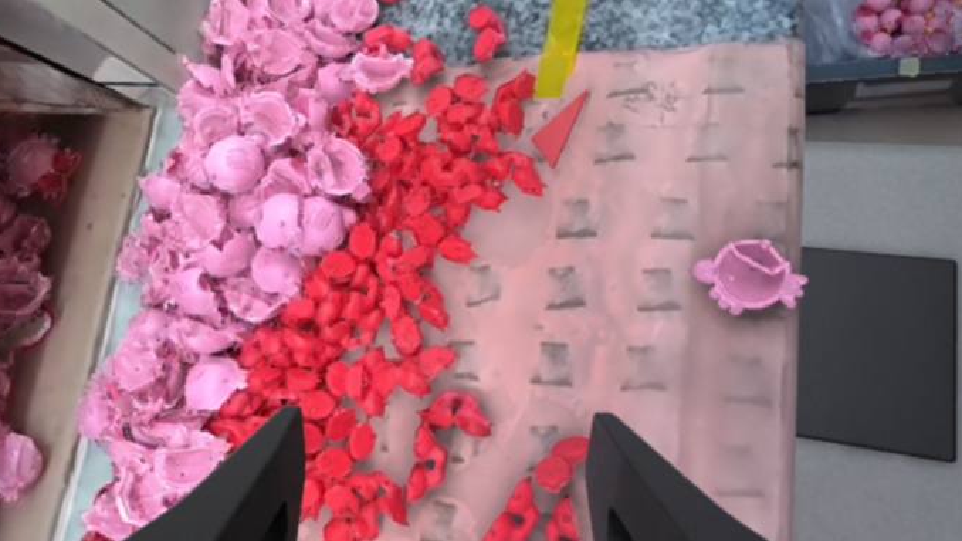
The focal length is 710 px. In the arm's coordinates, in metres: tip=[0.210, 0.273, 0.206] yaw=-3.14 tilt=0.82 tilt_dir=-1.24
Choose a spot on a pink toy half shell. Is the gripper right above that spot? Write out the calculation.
Pink toy half shell: at (752, 267)
Spot straight below the gripper: (586, 440)
Error right in the image: about 0.071 m
Error up in the image: about 0.071 m
Image right, in the arm's axes = (cos(yaw), sin(yaw)) = (cos(-3.14), sin(-3.14)) = (-1.000, -0.002)
Image up, in the arm's axes = (-sin(yaw), cos(yaw)) = (0.002, -1.000)
Move = error right * image right + error up * image up = 0.071 * (-1.000, -0.002) + 0.071 * (0.002, -1.000) = (-0.071, -0.071) m
New position = tip + move = (0.210, 0.273) + (-0.071, -0.071) = (0.139, 0.202) m
Length of the move = sqrt((-0.071)^2 + (-0.071)^2) = 0.100 m
Lined up (within 0.02 m)? 0.100 >= 0.02, so no
